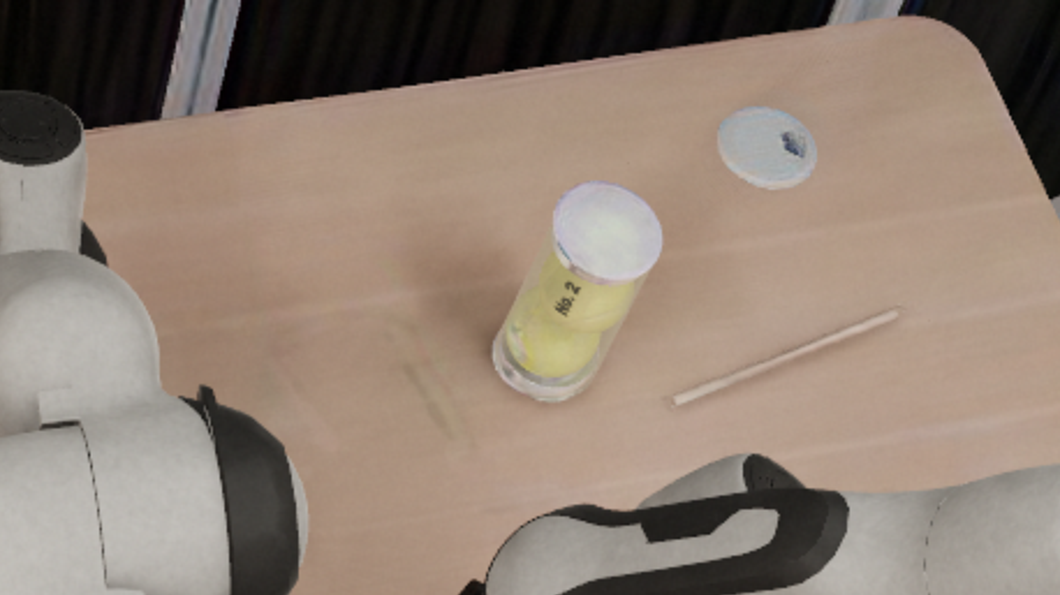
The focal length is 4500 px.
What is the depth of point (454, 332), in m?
3.135
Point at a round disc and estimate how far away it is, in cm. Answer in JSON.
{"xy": [781, 140], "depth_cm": 329.0}
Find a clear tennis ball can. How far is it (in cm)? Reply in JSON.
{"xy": [556, 362], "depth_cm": 307.7}
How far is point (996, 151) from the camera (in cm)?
333.2
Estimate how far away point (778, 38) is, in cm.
334.4
